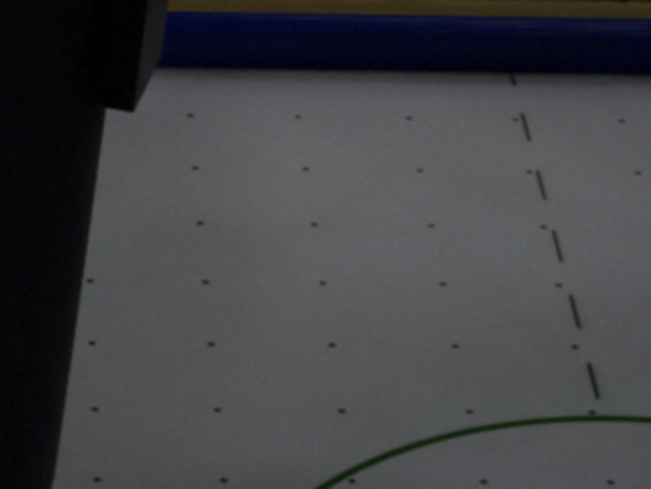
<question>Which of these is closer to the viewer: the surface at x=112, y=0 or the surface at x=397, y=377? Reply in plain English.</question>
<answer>The surface at x=112, y=0 is closer.</answer>
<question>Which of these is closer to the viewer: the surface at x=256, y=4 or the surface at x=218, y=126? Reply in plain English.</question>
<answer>The surface at x=218, y=126 is closer.</answer>
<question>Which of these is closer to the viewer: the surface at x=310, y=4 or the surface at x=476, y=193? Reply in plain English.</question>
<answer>The surface at x=476, y=193 is closer.</answer>
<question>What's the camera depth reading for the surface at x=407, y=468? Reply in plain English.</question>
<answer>It's roughly 68.7 cm from the lens.</answer>
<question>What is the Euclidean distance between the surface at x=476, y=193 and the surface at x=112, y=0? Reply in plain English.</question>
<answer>Close to 26.6 cm.</answer>
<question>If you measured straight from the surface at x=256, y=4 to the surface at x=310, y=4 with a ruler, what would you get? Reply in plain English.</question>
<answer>Just about 1.7 cm.</answer>
